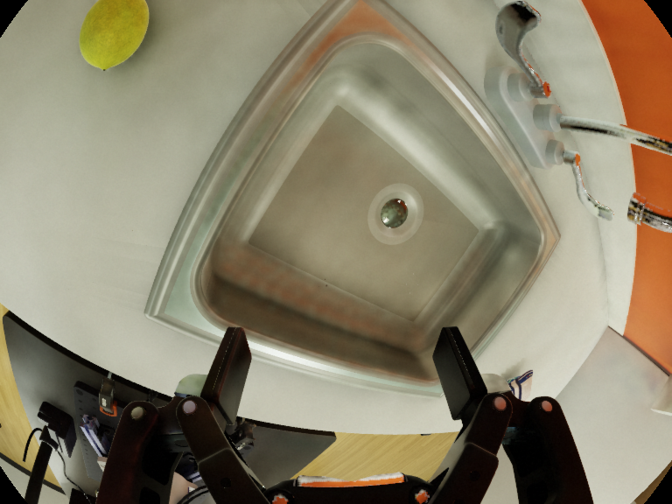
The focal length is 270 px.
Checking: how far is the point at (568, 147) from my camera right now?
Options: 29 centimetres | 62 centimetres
29 centimetres

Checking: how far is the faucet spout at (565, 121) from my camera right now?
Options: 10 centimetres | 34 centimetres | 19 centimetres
19 centimetres

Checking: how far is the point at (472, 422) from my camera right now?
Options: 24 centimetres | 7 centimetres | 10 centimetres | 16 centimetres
7 centimetres

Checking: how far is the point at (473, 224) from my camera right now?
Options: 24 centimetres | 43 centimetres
43 centimetres

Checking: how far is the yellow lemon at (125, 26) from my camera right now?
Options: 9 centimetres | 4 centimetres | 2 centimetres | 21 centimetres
9 centimetres

